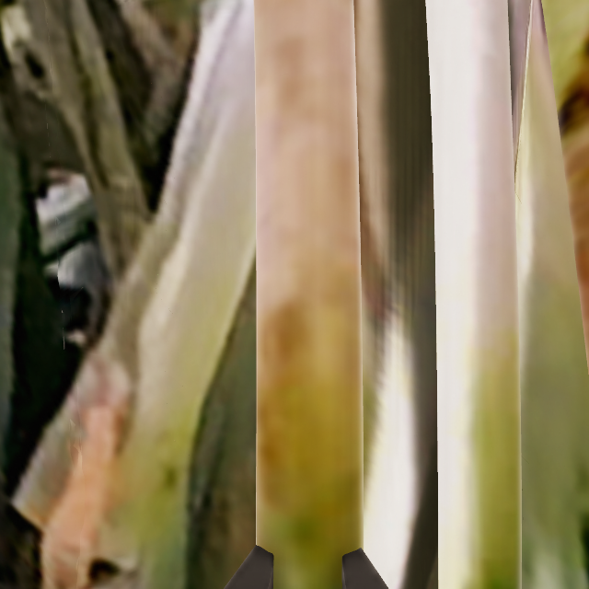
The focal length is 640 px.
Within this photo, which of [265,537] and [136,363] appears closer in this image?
[265,537]

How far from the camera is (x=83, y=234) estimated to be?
0.695 ft

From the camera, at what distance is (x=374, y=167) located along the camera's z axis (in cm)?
18.9

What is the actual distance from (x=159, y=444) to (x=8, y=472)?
5.2 cm

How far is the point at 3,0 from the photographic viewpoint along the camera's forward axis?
0.22 metres

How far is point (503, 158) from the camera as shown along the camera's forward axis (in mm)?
147

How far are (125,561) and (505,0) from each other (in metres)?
0.18

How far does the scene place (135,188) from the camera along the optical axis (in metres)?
0.20

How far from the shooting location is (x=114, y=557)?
0.572 ft

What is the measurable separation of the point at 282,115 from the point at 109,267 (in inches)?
4.14

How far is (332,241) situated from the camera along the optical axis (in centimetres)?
10.7

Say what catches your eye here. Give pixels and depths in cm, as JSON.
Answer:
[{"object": "green onion", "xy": [319, 490], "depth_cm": 10.0}]

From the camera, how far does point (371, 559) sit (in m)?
0.15

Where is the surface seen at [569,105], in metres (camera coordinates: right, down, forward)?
(0.059, -0.041, 0.137)

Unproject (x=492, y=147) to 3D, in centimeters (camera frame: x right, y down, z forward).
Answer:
(4.6, -3.4, 14.7)

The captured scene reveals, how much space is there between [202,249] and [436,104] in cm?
7.3

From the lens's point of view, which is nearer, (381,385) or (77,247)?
(381,385)

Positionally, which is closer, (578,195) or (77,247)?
(578,195)
